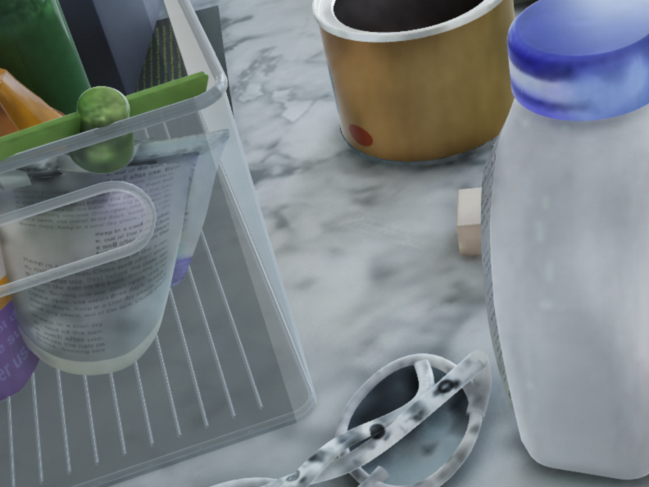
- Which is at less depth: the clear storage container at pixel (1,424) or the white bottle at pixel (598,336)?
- The white bottle
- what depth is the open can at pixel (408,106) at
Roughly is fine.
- 0.46 m
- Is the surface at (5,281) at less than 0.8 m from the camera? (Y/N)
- Y
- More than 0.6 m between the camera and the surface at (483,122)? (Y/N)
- N
